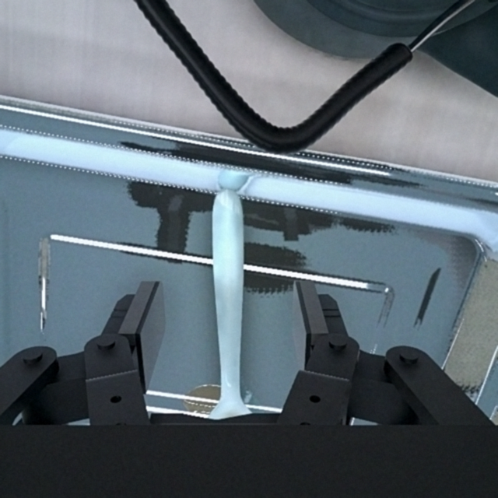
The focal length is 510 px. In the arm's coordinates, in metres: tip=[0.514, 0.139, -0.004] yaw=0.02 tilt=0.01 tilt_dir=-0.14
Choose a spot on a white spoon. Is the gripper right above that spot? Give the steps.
White spoon: pixel (222, 215)
Spot straight below the gripper: (229, 278)
Offset right in the picture ≈ -0.002 m
Offset up in the picture ≈ 0.026 m
Picture right, in the arm's axes = (cos(yaw), sin(yaw)) = (cos(0.02), sin(0.02)) = (1.000, 0.020)
Picture up, in the arm's axes = (-sin(yaw), cos(yaw)) = (-0.020, 1.000)
Move = offset right · picture right + offset up · picture up = -0.002 · (1.000, 0.020) + 0.026 · (-0.020, 1.000) = (-0.003, 0.026) m
Goal = tip + move = (0.514, 0.139) + (-0.003, 0.026) = (0.511, 0.165) m
Length of the move = √((-0.003)² + 0.026²) = 0.026 m
Lined up (within 0.02 m)? 0.026 ≥ 0.02, so no
